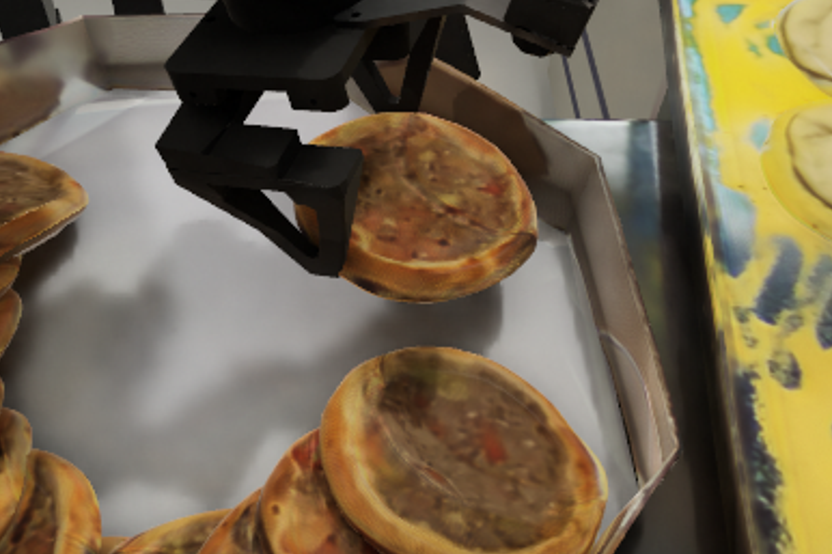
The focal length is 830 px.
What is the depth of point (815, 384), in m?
0.36
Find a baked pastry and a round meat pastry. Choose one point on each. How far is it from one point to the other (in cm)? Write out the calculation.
Baked pastry: pixel (425, 486), depth ≈ 29.3 cm
Round meat pastry: pixel (468, 205), depth ≈ 35.8 cm
Offset across the image ≈ 10.3 cm
Depth offset = 35.8 - 29.3 = 6.5 cm
Total distance = √(offset across the image² + depth offset²) = √(10.3² + 6.5²) = 12.2 cm
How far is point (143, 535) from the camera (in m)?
0.28
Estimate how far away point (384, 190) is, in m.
0.35
